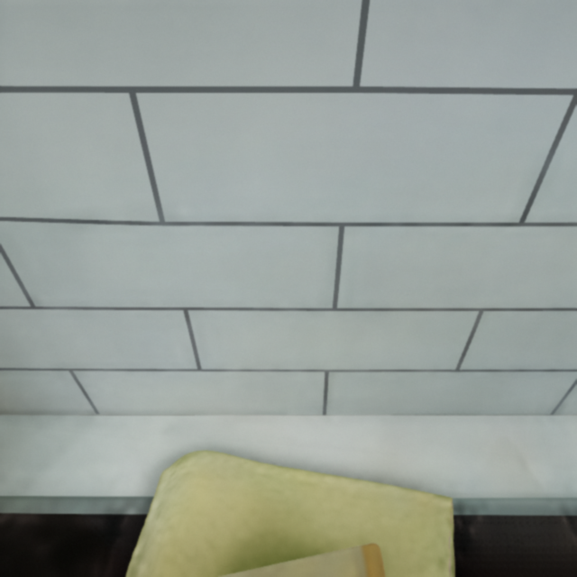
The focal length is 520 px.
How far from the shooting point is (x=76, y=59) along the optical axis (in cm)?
10.8

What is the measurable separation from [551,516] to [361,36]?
18.2cm

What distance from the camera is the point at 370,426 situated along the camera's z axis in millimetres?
220

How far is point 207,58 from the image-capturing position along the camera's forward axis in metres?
0.108

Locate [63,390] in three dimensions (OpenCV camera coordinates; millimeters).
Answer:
(-91, 41, 209)

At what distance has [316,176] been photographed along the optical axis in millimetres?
130

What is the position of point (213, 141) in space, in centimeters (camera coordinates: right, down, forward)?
(-1.8, -3.5, 12.3)

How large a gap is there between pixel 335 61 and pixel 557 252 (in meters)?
0.089

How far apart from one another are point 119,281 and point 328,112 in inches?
3.31

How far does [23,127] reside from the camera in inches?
4.73

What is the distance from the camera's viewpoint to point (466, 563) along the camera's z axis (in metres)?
0.181

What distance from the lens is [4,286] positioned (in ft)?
0.530

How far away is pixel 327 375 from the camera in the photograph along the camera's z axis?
0.656 ft

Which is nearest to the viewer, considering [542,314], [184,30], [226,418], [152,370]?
[184,30]

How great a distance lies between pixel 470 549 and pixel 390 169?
14.1 centimetres

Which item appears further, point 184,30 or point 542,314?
point 542,314

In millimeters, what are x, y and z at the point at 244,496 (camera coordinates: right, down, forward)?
(-16, 76, 190)

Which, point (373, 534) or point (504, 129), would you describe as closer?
point (504, 129)

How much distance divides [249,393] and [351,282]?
0.076 meters

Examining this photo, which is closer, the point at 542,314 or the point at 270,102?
the point at 270,102

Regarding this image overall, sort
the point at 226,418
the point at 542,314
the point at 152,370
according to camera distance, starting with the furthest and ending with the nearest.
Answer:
the point at 226,418 > the point at 152,370 > the point at 542,314

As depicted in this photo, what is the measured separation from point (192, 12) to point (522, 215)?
0.097m

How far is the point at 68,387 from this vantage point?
0.207 meters
